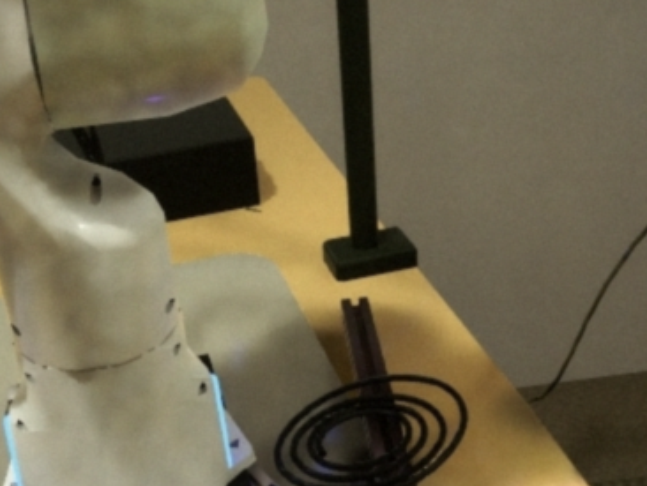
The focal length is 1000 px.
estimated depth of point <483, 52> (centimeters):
172
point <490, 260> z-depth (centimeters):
191
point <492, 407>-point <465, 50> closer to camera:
point <492, 407>
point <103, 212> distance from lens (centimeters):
58
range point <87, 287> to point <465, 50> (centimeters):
124
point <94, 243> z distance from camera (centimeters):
57
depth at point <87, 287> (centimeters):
57
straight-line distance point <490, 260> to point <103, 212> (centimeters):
140
